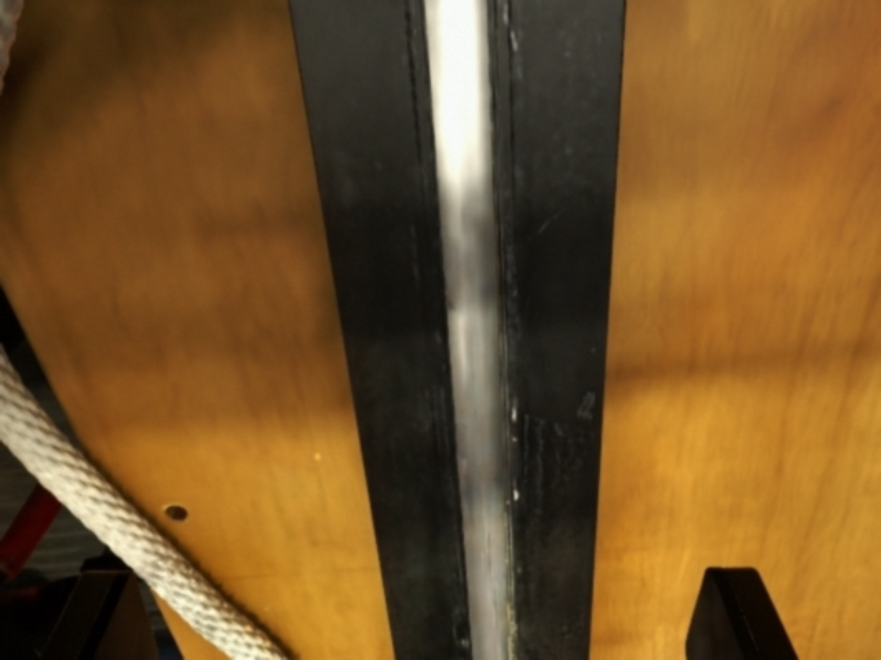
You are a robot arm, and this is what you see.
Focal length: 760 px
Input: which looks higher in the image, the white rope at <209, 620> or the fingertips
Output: The fingertips.
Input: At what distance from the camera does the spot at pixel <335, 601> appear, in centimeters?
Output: 33.6 centimetres.
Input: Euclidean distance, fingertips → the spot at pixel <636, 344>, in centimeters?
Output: 15.4 centimetres.
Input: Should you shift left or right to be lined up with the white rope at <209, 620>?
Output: Left.
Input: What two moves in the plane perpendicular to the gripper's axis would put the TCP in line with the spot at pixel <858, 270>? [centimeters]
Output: 13.9 centimetres right, 1.4 centimetres down.
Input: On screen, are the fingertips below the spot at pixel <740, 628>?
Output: No.
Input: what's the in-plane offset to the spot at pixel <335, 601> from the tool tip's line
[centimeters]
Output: 4.4 centimetres left, 18.1 centimetres down.
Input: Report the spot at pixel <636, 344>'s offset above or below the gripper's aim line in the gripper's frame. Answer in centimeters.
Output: 4.3 centimetres down.
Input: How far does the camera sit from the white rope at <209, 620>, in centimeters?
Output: 32.1 centimetres.
